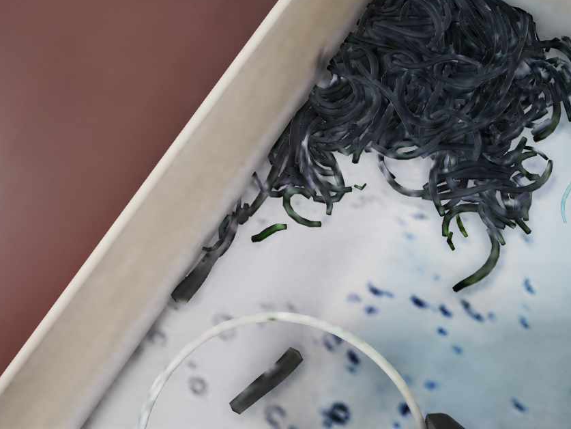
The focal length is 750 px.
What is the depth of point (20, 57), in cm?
18.4
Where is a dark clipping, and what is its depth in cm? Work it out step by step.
Position in the image: (198, 272)
Edges: (176, 301), (237, 226)
Span in pixels = √((237 - 176)² + (301 - 226)²) = 97 px
True span ≈ 2.1 cm
Depth = focal length · true span / span in pixels = 750 · 2.1 / 97 = 16.2 cm
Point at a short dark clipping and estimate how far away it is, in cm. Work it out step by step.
Position in the image: (286, 366)
Edges: (234, 411), (299, 352)
Span in pixels = √((299 - 234)² + (411 - 352)²) = 88 px
True span ≈ 1.8 cm
Depth = focal length · true span / span in pixels = 750 · 1.8 / 88 = 15.3 cm
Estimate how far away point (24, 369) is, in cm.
10.8
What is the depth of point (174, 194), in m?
0.126
